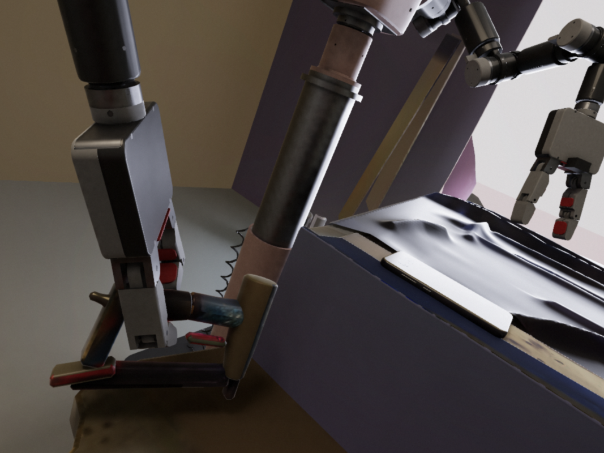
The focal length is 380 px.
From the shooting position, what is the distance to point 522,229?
47.41 inches

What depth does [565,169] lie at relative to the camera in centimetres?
92.9

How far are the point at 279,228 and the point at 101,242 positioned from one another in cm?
72.3

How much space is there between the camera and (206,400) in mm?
515

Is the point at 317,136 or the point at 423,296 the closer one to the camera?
the point at 423,296

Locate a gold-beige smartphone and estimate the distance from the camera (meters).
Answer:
(401, 261), 0.537 meters

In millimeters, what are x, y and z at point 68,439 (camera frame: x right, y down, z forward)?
(-760, 690, 1206)

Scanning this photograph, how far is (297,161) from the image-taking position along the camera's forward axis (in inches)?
38.53

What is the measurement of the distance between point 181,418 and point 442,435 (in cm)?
31.5

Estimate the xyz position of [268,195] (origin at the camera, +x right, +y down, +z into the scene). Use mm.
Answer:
(-92, -86, 1039)

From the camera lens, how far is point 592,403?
0.400 metres

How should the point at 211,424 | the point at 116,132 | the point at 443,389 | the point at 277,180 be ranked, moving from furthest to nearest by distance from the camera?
the point at 277,180, the point at 211,424, the point at 443,389, the point at 116,132

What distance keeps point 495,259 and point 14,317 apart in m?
1.788

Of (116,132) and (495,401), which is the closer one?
(116,132)

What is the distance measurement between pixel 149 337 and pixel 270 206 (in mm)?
668

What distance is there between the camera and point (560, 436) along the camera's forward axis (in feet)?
1.278

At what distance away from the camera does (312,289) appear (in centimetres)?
54.6

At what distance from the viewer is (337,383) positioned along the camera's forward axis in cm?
53.3
